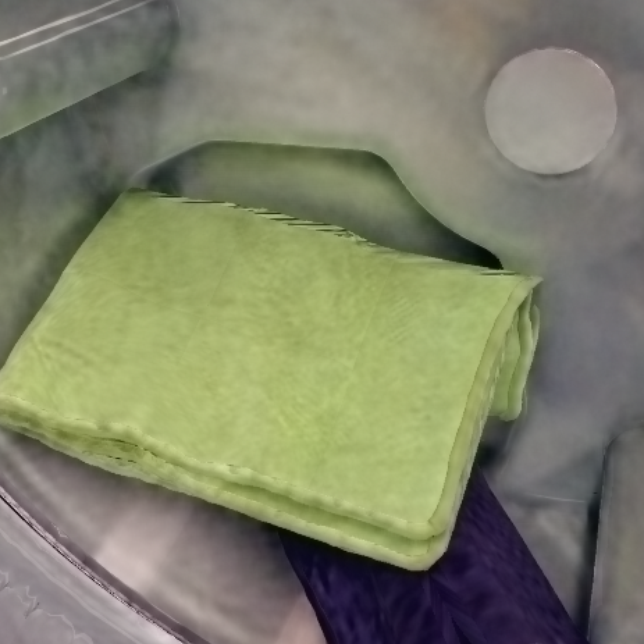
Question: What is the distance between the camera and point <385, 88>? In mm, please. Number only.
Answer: 183

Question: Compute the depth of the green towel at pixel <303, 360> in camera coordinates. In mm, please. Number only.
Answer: 184

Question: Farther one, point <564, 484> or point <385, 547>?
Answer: point <564, 484>

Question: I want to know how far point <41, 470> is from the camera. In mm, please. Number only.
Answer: 190

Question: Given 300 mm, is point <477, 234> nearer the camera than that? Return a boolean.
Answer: true

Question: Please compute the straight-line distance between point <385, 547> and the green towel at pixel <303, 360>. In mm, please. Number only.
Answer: 42

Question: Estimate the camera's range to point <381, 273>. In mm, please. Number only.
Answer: 196

